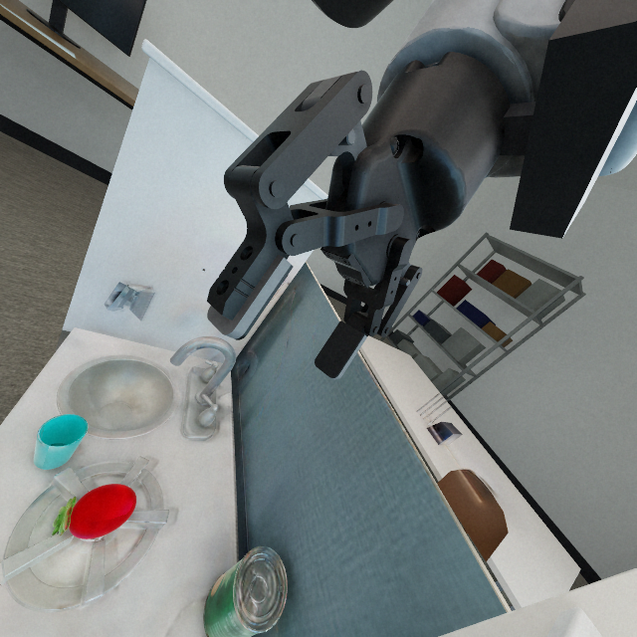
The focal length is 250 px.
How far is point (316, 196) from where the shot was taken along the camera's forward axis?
41.7 cm

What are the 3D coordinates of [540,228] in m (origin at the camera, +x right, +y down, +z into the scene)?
(0.123, -0.050, 0.135)

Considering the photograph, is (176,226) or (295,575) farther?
(176,226)

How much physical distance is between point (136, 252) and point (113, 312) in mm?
128

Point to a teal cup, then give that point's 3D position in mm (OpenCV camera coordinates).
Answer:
(56, 448), at (-283, 140, 265)

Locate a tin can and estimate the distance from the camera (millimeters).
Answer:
[261,572], 278 millimeters

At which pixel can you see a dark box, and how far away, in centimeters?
(438, 431), 120.9 centimeters

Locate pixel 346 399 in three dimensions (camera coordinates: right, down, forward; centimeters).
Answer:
(3.8, 10.8, 32.6)

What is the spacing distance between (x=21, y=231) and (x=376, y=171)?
5.750 feet

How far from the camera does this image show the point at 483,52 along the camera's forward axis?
107mm

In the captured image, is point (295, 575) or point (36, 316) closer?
point (295, 575)

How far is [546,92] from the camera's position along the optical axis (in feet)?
0.286

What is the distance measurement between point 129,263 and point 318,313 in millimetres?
318

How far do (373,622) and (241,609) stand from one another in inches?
5.20

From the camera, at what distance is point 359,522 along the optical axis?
0.838ft

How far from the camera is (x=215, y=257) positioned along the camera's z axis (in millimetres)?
429

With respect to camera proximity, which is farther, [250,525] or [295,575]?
[250,525]

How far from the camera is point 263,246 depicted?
9.0 centimetres

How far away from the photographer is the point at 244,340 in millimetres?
562

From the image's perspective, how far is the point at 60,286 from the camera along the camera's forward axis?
1.040 meters

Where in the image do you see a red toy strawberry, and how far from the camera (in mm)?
(106, 506), 257 mm
